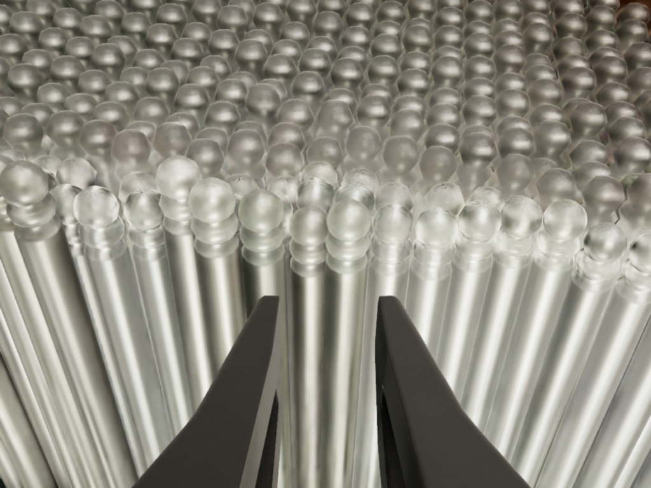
The distance from the fingertips to the metallic rod @ (337, 440) is 8 centimeters.
Projected onto the approach axis, the distance from the fingertips to the point at (550, 51) comes to 13 centimeters.
The point at (640, 300) is located 8 centimeters from the end effector's fingertips.
Aligning the TCP with the point at (127, 167) requires a shift to the left.
